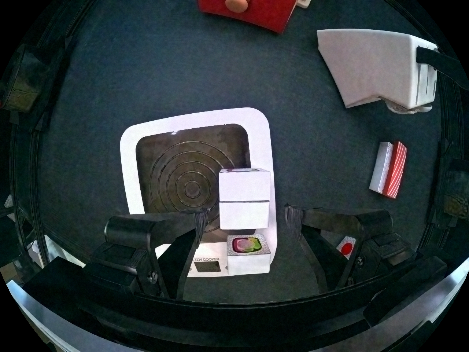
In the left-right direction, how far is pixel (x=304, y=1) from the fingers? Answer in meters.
Estimate: 0.096 m to the right.
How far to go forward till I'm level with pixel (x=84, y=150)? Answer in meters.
Estimated 0.070 m.
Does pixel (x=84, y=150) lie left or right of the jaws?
Hmm, left.
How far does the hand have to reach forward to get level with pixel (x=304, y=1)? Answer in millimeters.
91 mm in the pointing direction.
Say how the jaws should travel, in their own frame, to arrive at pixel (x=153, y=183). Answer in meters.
The gripper should go 0.090 m to the left, 0.013 m up and 0.032 m forward.
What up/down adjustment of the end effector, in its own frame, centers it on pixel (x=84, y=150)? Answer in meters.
Move the gripper 0.051 m up.
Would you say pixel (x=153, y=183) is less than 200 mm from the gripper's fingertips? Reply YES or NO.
YES.
